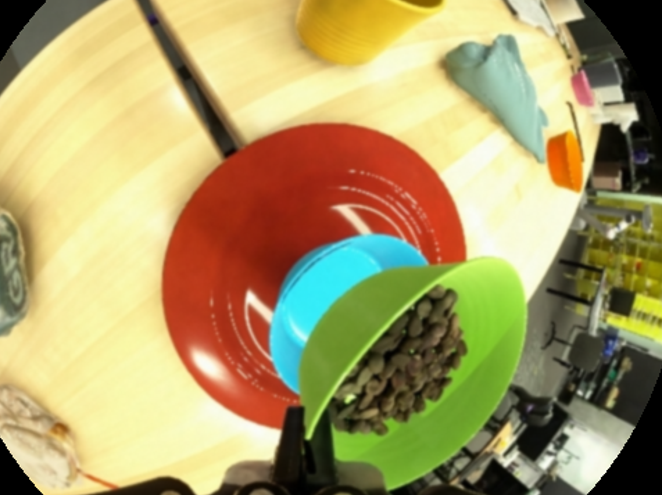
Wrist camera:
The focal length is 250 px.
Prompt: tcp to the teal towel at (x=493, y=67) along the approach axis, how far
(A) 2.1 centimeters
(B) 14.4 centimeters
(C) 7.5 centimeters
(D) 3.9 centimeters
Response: (C)

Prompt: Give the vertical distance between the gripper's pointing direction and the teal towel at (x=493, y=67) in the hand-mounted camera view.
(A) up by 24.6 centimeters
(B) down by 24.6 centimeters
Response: (A)

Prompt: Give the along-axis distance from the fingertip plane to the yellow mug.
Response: 1.8 centimeters

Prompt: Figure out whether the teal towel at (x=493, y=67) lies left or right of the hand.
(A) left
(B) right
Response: (B)

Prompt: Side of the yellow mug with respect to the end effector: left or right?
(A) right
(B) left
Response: (A)

